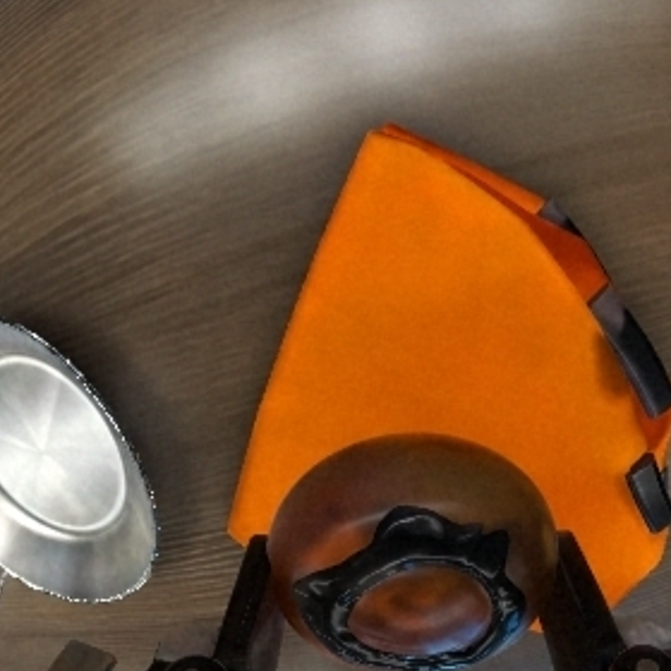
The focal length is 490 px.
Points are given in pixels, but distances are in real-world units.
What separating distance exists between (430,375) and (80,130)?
14.3 cm

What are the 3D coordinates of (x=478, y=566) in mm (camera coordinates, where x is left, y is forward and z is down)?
(-26, 80, 42)

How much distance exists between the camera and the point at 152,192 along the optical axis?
0.149 metres

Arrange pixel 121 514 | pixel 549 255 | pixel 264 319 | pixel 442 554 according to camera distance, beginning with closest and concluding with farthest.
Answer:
pixel 442 554
pixel 549 255
pixel 264 319
pixel 121 514

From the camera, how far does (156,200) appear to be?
0.491 ft

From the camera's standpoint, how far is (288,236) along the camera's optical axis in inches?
5.86

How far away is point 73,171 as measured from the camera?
14.9 cm

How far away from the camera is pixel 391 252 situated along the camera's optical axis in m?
0.131

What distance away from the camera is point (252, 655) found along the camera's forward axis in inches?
2.91

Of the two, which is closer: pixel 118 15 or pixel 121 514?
pixel 118 15

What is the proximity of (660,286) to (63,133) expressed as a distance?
8.26 inches

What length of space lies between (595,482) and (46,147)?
224mm

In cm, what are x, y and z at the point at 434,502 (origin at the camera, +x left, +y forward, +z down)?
(-1.7, 8.1, 2.9)

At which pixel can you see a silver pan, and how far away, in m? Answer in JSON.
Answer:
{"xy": [44, 442], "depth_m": 0.183}

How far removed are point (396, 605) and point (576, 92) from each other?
0.480ft

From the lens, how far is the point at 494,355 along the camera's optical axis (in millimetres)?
136

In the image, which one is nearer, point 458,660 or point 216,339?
point 458,660

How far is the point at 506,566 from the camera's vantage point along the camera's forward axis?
0.265 ft
